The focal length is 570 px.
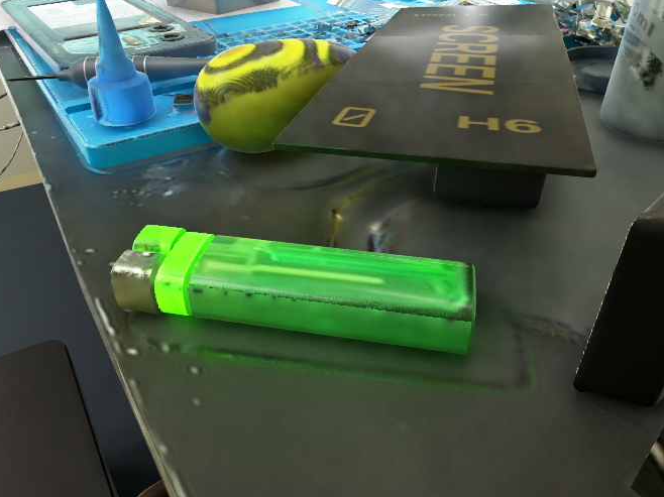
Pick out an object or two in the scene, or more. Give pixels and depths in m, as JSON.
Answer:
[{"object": "black screen protector packet", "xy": [436, 109], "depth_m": 0.156}, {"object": "green lighter", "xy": [328, 290], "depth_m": 0.125}]

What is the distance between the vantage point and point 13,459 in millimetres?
662

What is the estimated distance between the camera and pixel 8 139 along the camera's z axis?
1.786 metres

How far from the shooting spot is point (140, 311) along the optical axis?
0.446 feet

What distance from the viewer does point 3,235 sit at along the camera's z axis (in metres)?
1.558

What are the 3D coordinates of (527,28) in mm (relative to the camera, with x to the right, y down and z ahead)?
(71, -80, 213)

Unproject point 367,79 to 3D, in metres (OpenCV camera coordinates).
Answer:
(0.011, -0.053, 0.179)

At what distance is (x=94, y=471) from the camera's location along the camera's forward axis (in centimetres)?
65.1

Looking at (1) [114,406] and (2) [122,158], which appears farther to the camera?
(1) [114,406]

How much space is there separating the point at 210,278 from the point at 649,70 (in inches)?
6.80

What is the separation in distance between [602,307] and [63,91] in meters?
0.242

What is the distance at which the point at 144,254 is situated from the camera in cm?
13.5

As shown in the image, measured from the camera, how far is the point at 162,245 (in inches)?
5.47

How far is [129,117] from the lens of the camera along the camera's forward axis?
0.698 ft

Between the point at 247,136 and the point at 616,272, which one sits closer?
the point at 616,272

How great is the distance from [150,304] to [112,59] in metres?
0.116

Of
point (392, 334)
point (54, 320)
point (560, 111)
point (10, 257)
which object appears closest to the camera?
point (392, 334)

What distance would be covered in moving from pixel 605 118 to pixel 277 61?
0.426 ft
